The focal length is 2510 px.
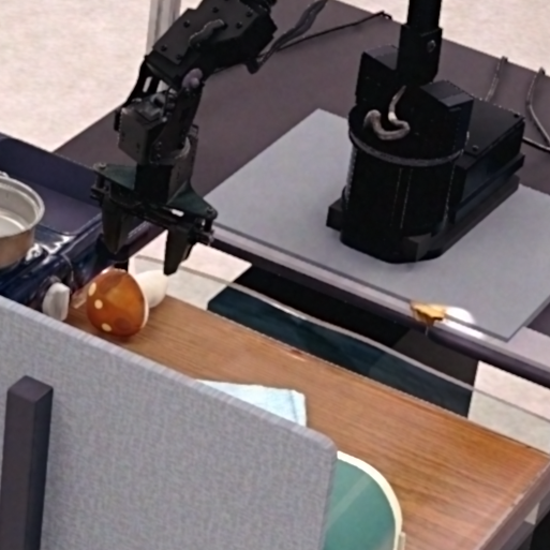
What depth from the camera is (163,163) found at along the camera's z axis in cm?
186.6

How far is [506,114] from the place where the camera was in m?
2.172

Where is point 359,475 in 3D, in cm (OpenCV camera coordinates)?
(5.3, 12.5, 156.0)

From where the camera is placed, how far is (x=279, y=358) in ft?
6.384

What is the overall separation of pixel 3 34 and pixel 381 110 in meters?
1.841

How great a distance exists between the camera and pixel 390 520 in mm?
1566

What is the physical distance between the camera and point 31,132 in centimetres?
357.6

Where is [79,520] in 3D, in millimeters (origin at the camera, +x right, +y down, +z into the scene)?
(-121, 152, 1555)

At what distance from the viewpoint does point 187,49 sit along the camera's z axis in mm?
1820

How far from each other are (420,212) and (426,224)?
1.5 centimetres

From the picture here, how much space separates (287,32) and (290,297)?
19.47 inches

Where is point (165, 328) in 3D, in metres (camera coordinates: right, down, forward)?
(-0.085, 0.042, 1.962)

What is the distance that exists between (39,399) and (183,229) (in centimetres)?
41.9

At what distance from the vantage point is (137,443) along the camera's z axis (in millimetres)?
1502

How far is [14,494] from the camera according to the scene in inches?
60.69

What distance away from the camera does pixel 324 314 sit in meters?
2.308

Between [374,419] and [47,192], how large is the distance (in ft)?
1.229

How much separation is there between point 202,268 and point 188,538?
1818mm
